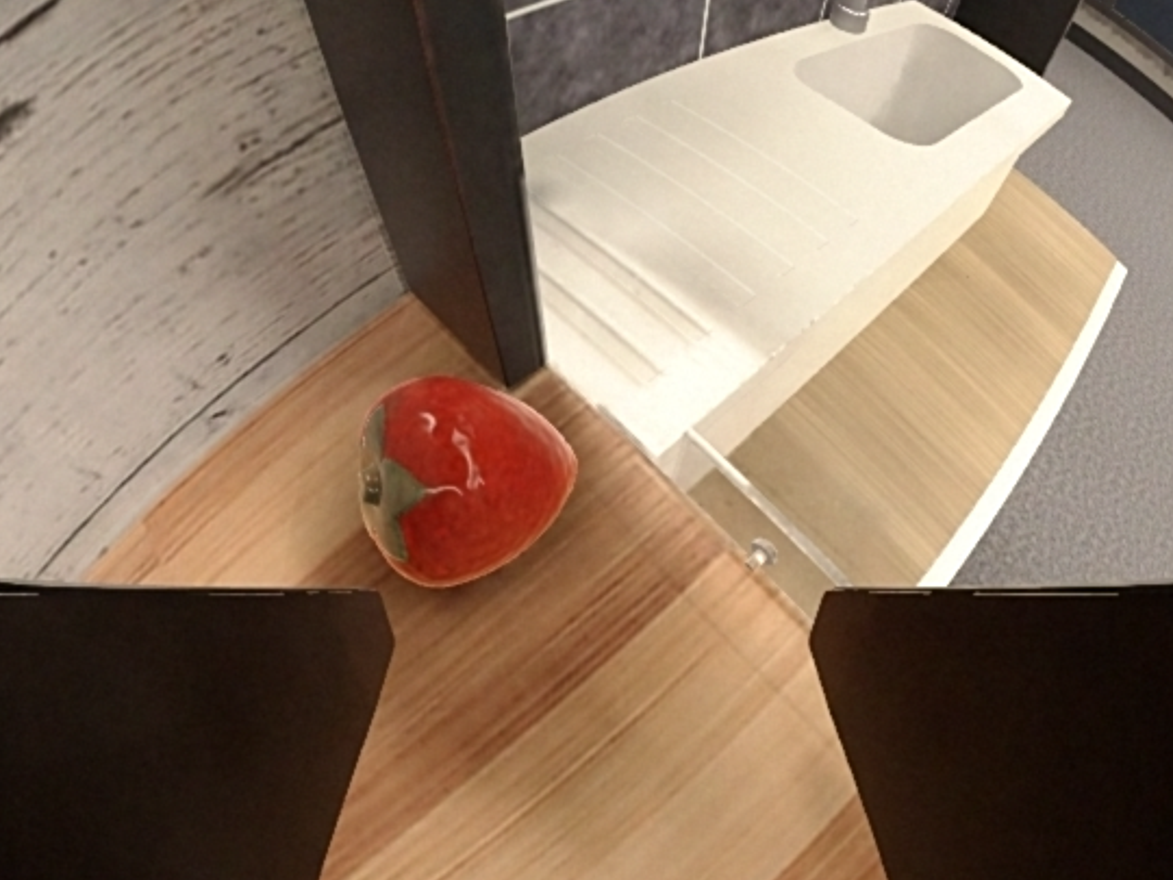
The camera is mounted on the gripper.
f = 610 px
width of the red strawberry in scene: 4.0 centimetres
